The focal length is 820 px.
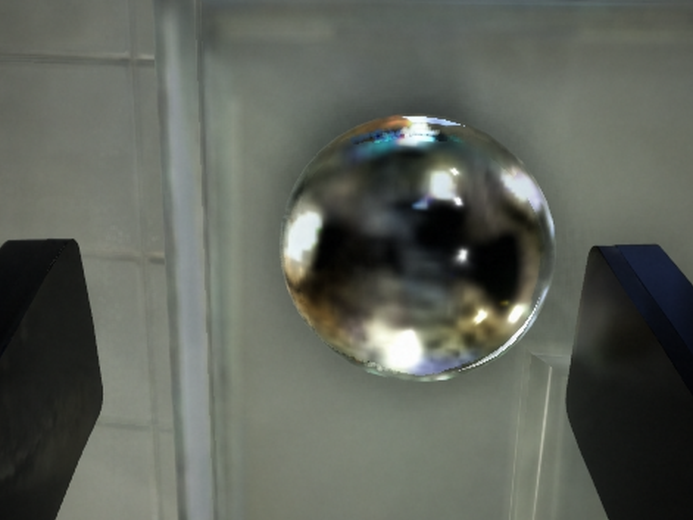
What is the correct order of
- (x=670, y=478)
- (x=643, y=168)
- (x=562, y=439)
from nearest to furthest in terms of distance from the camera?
(x=670, y=478)
(x=643, y=168)
(x=562, y=439)

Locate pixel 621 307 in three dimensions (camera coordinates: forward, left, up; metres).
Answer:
(0.075, -0.025, -0.004)

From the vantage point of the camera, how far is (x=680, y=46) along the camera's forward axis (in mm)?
105

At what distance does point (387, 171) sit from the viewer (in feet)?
0.300

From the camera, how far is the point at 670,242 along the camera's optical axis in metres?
0.112

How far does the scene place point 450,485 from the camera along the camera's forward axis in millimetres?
129

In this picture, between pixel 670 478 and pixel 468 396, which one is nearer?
pixel 670 478

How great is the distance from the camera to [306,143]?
0.117 meters

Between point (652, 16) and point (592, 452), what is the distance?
0.185ft

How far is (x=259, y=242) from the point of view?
0.123 meters

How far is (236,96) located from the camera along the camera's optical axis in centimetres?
11.7

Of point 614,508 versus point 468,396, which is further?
point 468,396

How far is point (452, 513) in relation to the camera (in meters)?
0.131

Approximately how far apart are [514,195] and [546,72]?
0.025 meters

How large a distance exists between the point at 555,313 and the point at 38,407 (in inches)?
2.87

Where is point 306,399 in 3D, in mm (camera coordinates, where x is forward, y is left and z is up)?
(129, 6, -22)

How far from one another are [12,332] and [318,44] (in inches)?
2.45

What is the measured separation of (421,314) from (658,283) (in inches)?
1.10

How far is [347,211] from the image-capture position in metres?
0.093

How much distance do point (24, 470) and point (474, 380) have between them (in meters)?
0.071

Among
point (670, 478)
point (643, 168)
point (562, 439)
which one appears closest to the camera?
point (670, 478)

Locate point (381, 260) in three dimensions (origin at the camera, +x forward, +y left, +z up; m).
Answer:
(0.093, -0.004, 0.000)

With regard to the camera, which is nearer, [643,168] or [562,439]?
[643,168]
